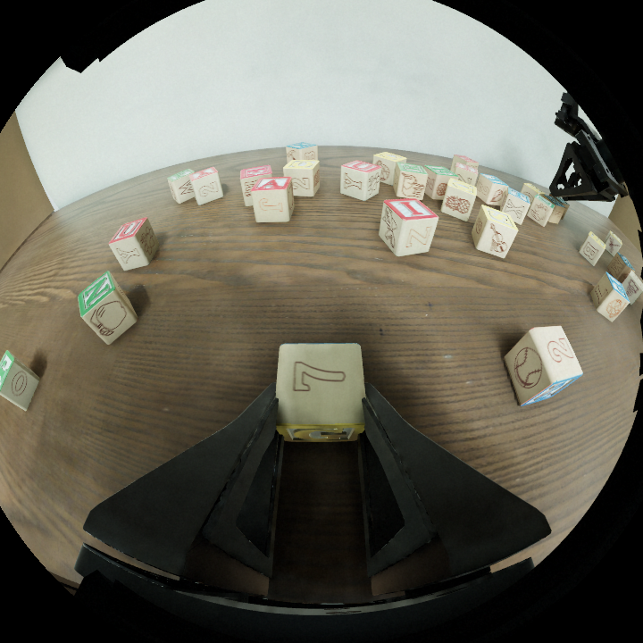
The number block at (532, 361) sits 93 millimetres from the camera.
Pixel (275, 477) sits 74 millimetres from the camera.
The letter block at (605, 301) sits 128 millimetres from the camera.
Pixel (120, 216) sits 246 millimetres from the camera.
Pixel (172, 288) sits 155 millimetres from the camera.
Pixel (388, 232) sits 169 millimetres from the camera.
